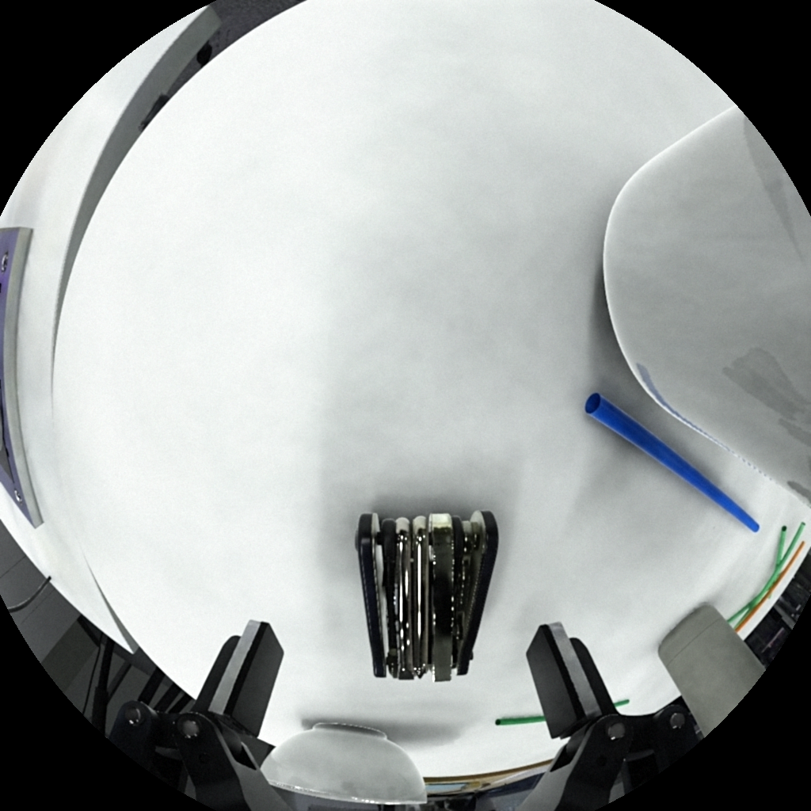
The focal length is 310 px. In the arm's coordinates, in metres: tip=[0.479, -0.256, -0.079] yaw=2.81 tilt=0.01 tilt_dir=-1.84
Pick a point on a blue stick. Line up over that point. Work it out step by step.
Blue stick: at (649, 443)
Spot straight below the gripper: (403, 609)
Error right in the picture ≈ 0.093 m
Error up in the picture ≈ 0.058 m
Picture right, in the arm's axes = (cos(yaw), sin(yaw)) = (cos(2.81), sin(2.81)) = (-0.946, 0.326)
Picture up, in the arm's axes = (-sin(yaw), cos(yaw)) = (-0.326, -0.946)
Move = error right · picture right + error up · picture up = 0.093 · (-0.946, 0.326) + 0.058 · (-0.326, -0.946) = (-0.107, -0.025) m
Goal = tip + move = (0.479, -0.256) + (-0.107, -0.025) = (0.372, -0.281) m
Length of the move = √((-0.107)² + (-0.025)²) = 0.110 m
Lined up before the move (within 0.02 m)? 0.110 ≥ 0.02, so no
